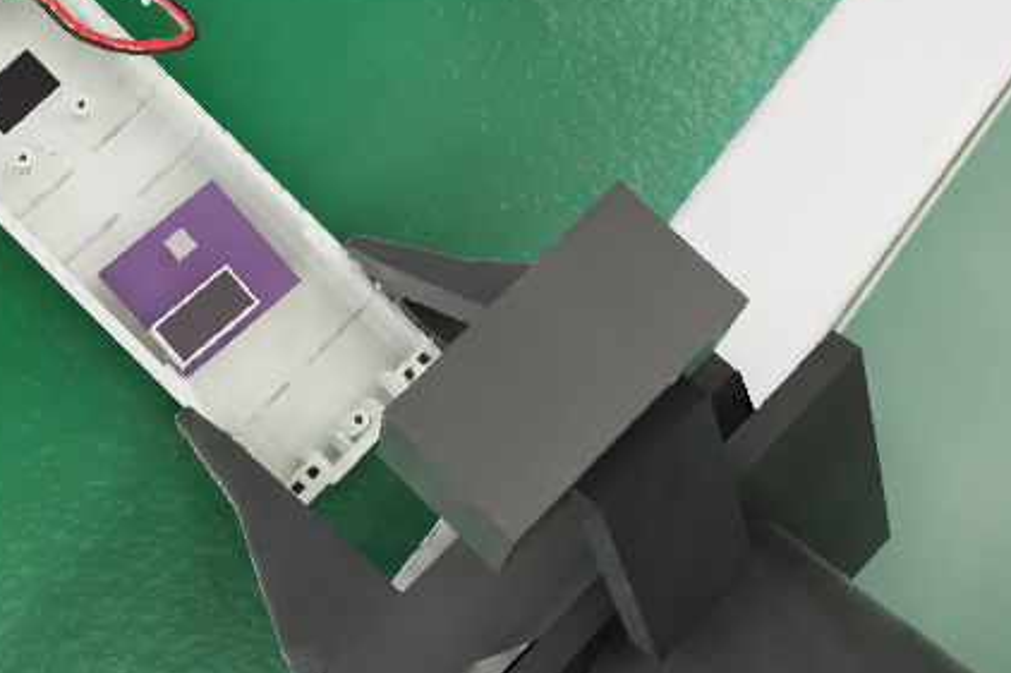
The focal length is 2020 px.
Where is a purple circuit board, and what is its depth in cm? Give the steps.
Position in the image: (207, 257)
Opposite edges: (141, 326), (256, 228)
Apparent size = sqrt((256 - 141)^2 + (326 - 228)^2) = 151 px
Actual size ≈ 2.9 cm
Depth = focal length * actual size / apparent size = 2020 * 2.9 / 151 = 38.8 cm
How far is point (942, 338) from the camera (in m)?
0.415
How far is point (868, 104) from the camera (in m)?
0.429
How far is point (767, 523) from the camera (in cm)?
32.0
